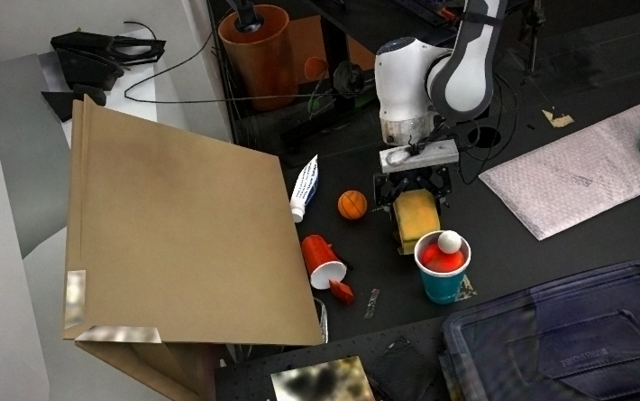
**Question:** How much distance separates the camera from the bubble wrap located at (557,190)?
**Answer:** 4.1 ft.

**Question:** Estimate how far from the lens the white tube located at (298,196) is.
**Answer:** 4.3 ft.

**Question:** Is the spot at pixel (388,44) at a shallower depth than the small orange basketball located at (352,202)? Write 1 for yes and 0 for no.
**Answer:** 1

